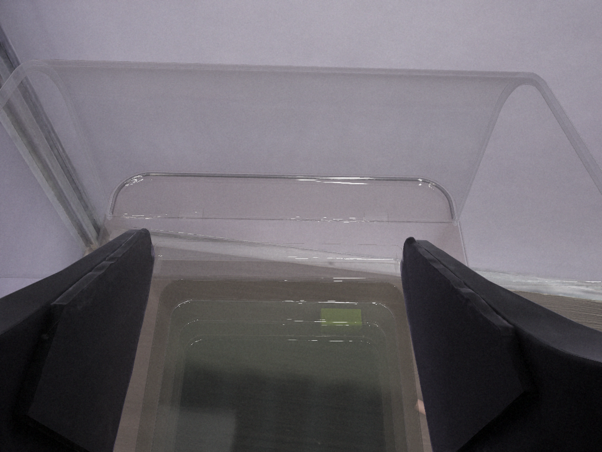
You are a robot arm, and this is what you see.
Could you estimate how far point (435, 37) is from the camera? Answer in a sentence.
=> That's 44.2 cm.
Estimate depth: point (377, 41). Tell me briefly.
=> Depth: 45.1 cm.
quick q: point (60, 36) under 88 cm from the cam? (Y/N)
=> Y
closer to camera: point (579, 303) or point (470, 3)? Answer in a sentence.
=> Point (470, 3) is nearer.
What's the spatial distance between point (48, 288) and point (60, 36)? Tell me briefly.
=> Roughly 46.4 cm.
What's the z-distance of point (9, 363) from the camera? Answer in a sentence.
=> It's 8.1 cm away.
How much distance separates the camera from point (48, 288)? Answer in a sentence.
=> I'd estimate 10.0 cm.
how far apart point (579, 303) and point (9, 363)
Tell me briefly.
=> Approximately 74.3 cm.
